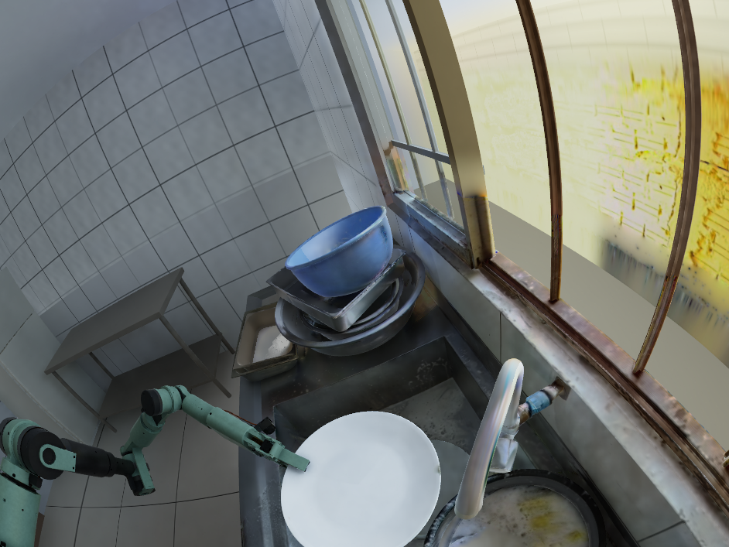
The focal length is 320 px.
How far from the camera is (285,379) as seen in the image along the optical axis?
2.849 feet

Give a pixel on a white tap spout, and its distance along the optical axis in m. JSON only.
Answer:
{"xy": [497, 415], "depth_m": 0.204}

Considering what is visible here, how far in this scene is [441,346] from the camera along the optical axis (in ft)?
2.755

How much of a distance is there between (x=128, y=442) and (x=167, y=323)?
1.308m

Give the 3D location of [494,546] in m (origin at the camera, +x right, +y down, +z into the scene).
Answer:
(0.203, 0.432, 0.341)

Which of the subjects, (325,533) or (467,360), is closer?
(325,533)

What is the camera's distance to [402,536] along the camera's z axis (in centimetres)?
32.5

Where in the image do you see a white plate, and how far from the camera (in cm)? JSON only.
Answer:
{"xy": [388, 496], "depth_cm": 39.6}

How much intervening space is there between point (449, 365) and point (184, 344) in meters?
1.716

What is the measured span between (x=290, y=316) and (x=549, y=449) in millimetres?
790

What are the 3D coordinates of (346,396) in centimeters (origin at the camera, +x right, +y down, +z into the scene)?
(-5.1, 34.4, 84.4)

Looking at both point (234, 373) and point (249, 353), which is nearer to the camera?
point (234, 373)

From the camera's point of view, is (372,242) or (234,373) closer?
(372,242)

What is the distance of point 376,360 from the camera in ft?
2.721

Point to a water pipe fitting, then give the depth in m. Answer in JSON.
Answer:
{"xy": [554, 390], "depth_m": 0.378}

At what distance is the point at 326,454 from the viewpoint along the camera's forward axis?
1.623ft

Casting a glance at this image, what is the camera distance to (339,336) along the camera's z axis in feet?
2.772

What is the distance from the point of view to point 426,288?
3.273ft

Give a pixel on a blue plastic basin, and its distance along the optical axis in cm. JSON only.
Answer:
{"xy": [314, 263], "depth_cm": 72.7}

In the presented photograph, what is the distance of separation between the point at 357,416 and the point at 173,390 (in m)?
0.399

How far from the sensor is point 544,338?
0.439 metres
